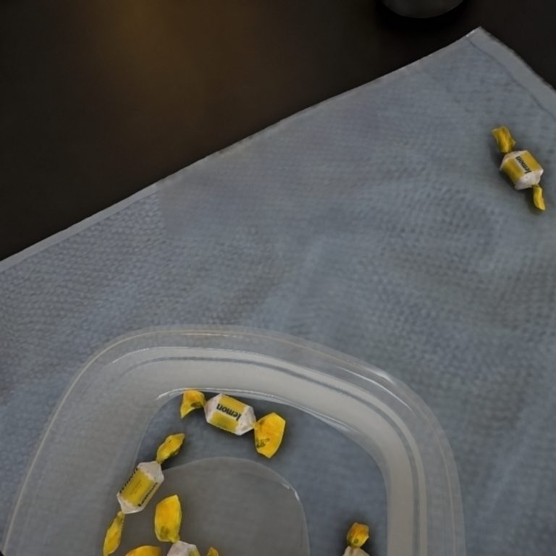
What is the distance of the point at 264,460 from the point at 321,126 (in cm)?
20.5

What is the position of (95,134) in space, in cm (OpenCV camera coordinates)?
(-13.0, -10.2, 33.7)

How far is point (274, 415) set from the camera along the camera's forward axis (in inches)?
9.25

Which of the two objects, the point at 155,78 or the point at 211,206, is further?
the point at 155,78

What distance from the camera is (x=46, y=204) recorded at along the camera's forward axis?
12.57 inches

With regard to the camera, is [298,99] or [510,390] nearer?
[510,390]

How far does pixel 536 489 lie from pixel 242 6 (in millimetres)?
374

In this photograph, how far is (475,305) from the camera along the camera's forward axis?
25.2 cm

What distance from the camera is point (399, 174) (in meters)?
0.285

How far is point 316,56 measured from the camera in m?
0.340

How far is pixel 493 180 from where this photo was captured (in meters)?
0.280

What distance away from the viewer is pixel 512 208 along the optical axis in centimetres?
26.9

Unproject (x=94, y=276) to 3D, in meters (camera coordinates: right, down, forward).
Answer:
(-0.111, -0.001, 0.286)

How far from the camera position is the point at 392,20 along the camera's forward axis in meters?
0.344

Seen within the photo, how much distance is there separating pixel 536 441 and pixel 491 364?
3.9 centimetres

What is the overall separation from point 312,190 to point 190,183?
0.080 meters

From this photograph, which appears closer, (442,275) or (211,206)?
(442,275)
